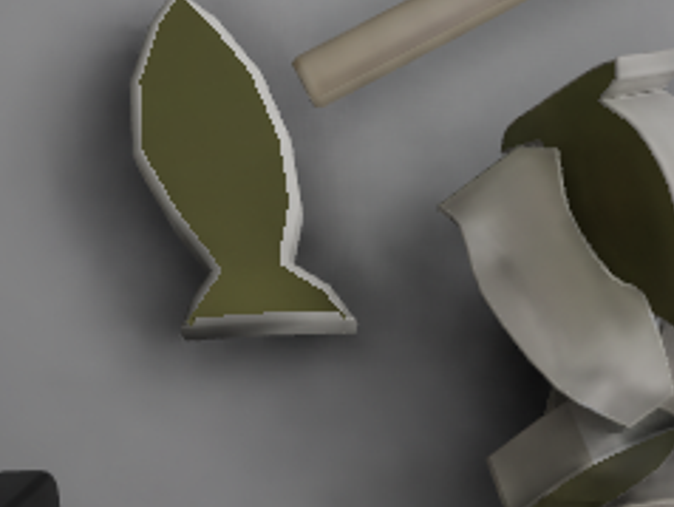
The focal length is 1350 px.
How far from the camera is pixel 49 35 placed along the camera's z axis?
226 millimetres

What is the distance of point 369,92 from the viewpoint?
0.22 metres

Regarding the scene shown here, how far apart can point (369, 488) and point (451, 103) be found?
0.06m

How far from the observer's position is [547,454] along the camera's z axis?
0.19m

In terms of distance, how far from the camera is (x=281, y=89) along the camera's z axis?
0.22 m

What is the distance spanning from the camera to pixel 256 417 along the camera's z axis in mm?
211

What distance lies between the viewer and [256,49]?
0.22 metres

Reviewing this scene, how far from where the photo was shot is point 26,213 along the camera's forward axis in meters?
0.22

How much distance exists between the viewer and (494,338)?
0.688 feet

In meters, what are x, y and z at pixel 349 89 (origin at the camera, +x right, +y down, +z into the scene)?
(0.002, -0.026, 0.213)

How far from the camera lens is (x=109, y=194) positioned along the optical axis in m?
0.22

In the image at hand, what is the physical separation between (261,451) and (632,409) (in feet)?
0.20

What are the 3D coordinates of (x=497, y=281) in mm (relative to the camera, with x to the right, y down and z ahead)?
(22, 4, 182)

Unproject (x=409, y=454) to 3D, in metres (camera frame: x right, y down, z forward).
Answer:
(0.011, 0.030, 0.208)

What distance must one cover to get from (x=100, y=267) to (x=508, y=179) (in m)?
0.07
